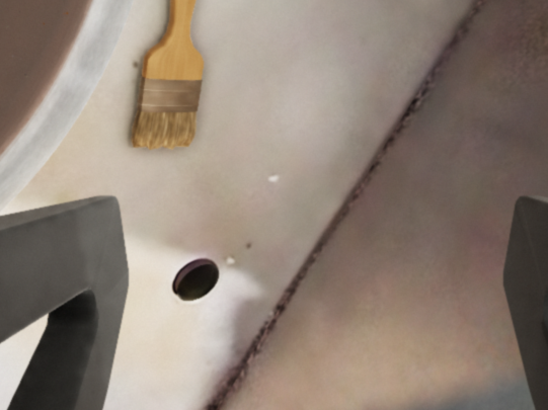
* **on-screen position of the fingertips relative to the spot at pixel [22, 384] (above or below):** Above
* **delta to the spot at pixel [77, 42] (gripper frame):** 0.115 metres left, 0.034 metres down and 0.256 metres forward
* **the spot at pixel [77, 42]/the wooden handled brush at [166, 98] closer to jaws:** The spot at pixel [77, 42]
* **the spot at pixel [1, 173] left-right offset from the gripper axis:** 0.155 metres left
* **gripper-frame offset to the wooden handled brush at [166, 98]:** 0.104 metres left, 0.115 metres down and 0.408 metres forward
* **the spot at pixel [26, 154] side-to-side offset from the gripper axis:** 0.143 metres left
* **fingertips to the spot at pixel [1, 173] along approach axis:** 0.225 metres
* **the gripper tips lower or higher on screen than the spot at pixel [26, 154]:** Lower
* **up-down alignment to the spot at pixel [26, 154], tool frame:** 0.086 metres down
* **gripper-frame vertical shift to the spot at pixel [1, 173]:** 0.094 metres down
